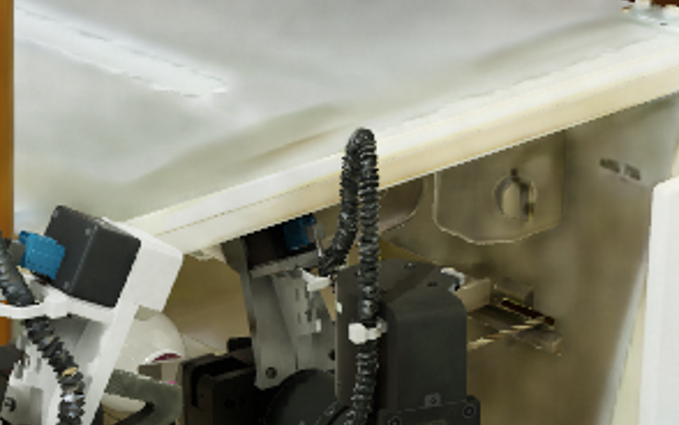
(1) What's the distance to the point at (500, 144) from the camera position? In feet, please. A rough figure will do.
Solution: ~5ft
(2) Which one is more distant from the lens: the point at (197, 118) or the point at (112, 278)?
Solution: the point at (197, 118)
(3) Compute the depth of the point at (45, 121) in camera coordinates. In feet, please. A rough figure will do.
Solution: ~5ft
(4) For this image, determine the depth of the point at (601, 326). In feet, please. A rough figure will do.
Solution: ~6ft
